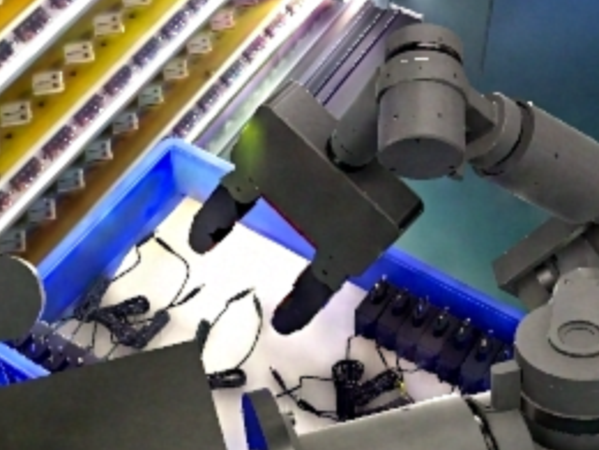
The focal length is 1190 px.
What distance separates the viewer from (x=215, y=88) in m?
2.128

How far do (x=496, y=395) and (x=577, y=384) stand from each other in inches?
2.23

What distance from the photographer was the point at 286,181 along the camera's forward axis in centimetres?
113.1

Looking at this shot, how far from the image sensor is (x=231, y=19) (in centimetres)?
222.9

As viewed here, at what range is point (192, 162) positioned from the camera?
1751 mm

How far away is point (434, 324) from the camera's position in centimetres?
159.5

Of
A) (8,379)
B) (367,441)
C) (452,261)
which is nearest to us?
(367,441)

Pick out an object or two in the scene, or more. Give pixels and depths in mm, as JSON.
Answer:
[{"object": "black adapter", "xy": [406, 349], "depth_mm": 1610}]

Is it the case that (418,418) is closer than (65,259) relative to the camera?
Yes

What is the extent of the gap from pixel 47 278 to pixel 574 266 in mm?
814

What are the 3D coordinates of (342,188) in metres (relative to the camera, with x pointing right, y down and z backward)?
(0.039, -0.034, -1.084)

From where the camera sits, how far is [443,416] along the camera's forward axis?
0.785m

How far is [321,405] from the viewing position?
1.600 metres

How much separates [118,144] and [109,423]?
4.440ft

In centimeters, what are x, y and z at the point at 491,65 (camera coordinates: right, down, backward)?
(43.0, -35.6, -266.6)

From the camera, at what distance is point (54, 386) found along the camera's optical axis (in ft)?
2.437

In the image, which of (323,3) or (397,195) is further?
(323,3)

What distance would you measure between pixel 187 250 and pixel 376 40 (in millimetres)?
835
